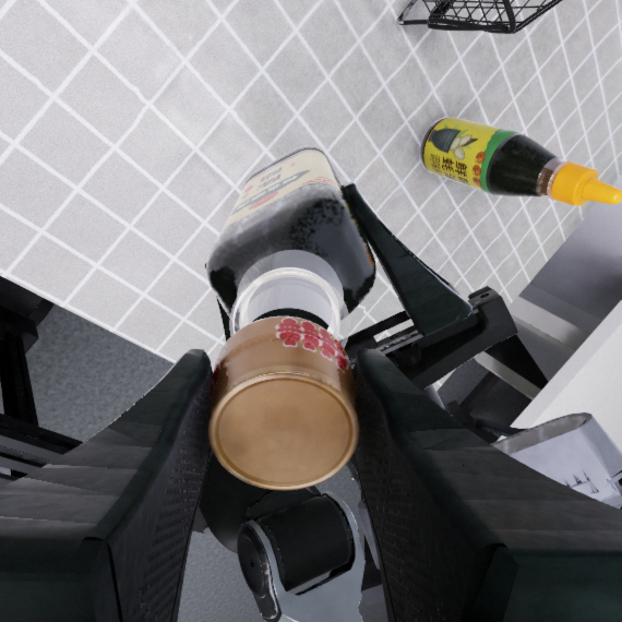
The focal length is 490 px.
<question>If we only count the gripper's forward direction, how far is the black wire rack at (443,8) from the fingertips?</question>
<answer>The gripper's remaining advance to be level with the black wire rack at (443,8) is 12.9 in.</answer>
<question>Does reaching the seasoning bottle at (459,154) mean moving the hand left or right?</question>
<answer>Relative to the end effector, the seasoning bottle at (459,154) falls on the right.</answer>
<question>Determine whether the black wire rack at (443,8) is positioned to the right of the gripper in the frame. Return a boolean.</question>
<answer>True</answer>
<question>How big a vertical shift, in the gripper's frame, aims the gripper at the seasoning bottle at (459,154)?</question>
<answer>Seen from the wrist camera, the seasoning bottle at (459,154) sits off the gripper axis vertically, at 0.2 in up.</answer>
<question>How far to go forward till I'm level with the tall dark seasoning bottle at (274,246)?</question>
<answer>In the pointing direction, the distance still to close between the jaws and the tall dark seasoning bottle at (274,246) is 2.3 in.</answer>
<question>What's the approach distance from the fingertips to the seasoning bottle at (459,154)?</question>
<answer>Moving straight along its axis, the tool tip reaches the level of the seasoning bottle at (459,154) after 13.8 in.</answer>
